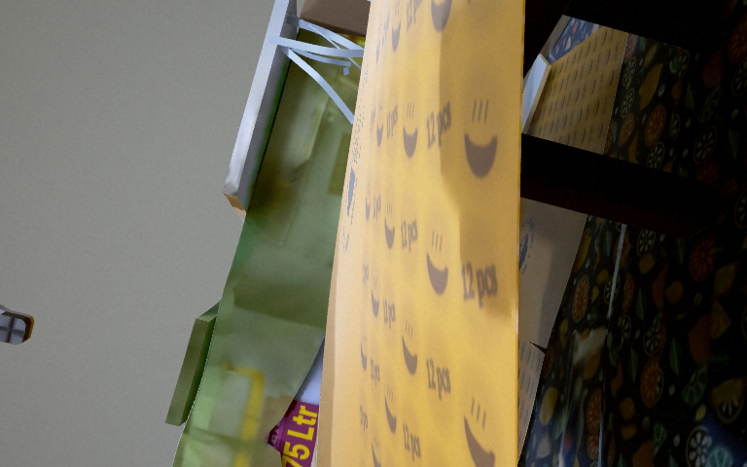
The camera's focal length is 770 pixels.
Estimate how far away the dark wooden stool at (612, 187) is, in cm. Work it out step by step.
Physical size ≈ 4.5 cm
Edges: (604, 218), (620, 159)
Size in pixels = √((620 − 604)² + (218 − 159)²) = 61 px
Distance = focal length × physical size / size in pixels = 770 × 4.5 / 61 = 56.8 cm
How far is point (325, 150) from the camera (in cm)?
140.3
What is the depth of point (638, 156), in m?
0.714
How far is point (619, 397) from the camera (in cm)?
63.2
